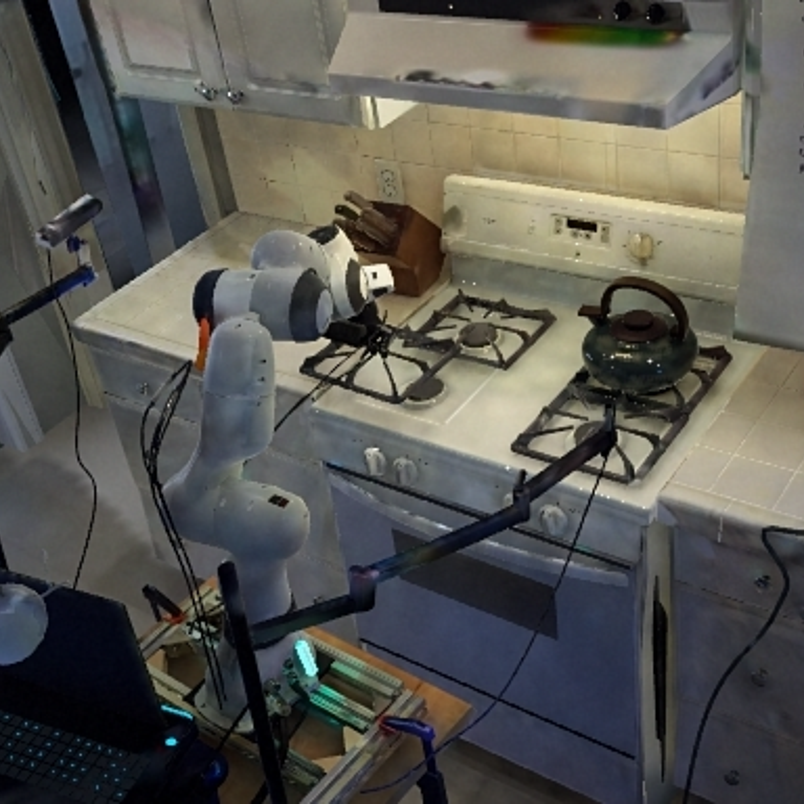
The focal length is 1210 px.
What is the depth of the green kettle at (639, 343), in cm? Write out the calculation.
Real size: about 21.6 cm
Edge pixels: (633, 276), (644, 391)
Size in the image = sqrt((644 - 633)^2 + (391 - 276)^2) = 116 px
Depth = focal length * real size / size in the image = 1210 * 21.6 / 116 = 225.3 cm
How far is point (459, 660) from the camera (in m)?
2.607
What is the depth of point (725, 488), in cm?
206.5
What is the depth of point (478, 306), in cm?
272.7
